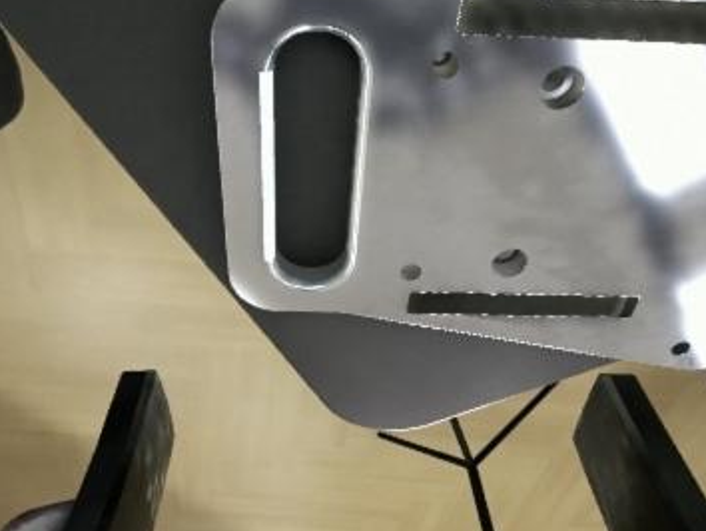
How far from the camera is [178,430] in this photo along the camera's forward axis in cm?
146.0

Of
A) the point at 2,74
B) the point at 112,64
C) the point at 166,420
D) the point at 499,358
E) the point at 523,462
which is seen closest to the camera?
the point at 166,420

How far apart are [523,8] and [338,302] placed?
12.4 centimetres

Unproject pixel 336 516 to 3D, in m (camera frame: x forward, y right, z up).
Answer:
(1.757, -0.058, -0.788)

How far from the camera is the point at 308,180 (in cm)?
21.7

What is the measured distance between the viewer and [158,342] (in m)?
1.265

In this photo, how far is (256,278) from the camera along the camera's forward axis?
0.721 feet

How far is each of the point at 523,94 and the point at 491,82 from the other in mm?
12

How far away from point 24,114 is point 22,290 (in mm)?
407

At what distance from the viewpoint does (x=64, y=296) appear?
1169mm

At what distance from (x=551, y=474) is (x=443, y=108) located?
172.6cm

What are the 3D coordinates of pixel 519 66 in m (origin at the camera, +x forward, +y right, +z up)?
(0.176, 0.051, 0.062)

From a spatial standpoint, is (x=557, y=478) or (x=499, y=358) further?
(x=557, y=478)

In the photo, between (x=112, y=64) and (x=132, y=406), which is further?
(x=112, y=64)

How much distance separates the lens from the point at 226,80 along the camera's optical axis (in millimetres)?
172

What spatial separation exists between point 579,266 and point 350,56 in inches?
4.76

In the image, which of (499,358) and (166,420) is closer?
(166,420)

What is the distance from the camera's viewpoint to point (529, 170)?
198 millimetres

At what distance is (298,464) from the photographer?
5.183ft

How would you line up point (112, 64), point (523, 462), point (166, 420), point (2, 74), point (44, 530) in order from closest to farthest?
1. point (44, 530)
2. point (166, 420)
3. point (112, 64)
4. point (2, 74)
5. point (523, 462)

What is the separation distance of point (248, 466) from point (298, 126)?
152.9cm

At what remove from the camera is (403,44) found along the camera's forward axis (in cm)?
17.0

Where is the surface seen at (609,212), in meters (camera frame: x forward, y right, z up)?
(0.211, 0.094, 0.020)
